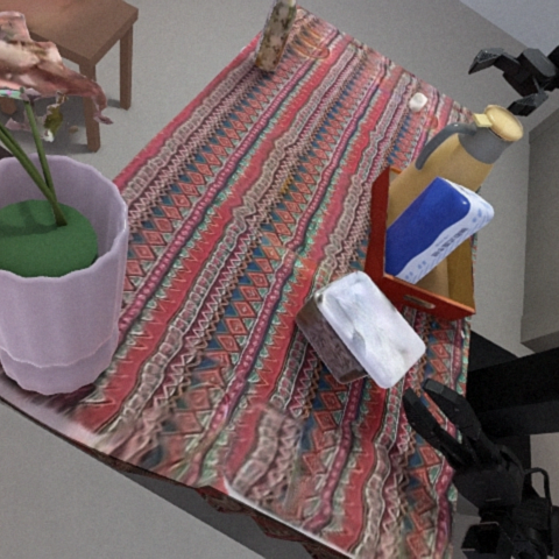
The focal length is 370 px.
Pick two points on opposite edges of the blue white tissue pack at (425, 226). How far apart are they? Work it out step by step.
Real size ≈ 12.0 cm
Endpoints: (406, 207), (450, 251)
Size in pixels = √((450 - 406)² + (251 - 207)²) = 62 px
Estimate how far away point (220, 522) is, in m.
1.135
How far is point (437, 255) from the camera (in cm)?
66.5
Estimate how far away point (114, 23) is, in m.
1.320
